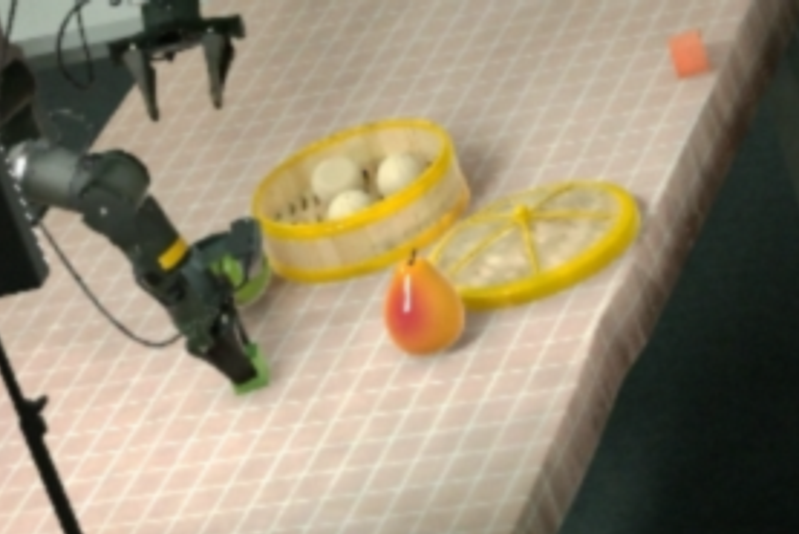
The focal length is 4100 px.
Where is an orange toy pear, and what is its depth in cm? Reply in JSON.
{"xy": [428, 298], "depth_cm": 393.7}
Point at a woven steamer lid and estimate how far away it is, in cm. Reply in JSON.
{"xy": [589, 223], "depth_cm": 404.7}
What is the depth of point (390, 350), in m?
4.01
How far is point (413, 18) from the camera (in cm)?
472.7
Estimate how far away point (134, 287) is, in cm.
434.6
